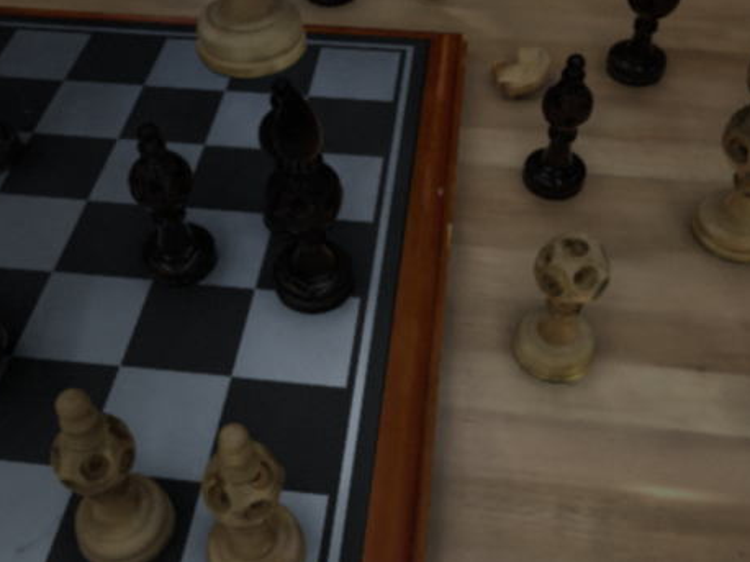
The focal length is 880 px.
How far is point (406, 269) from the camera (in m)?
0.338
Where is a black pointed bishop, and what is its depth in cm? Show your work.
Location: (311, 189)
Endpoints: (266, 205), (343, 196)
Apparent size = sqrt((343 - 266)**2 + (205 - 196)**2) = 78 px
True size ~ 2.6 cm
Distance = focal length * true size / apparent size = 880 * 2.6 / 78 = 29.3 cm
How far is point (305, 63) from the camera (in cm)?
43.1
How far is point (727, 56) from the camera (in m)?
0.466
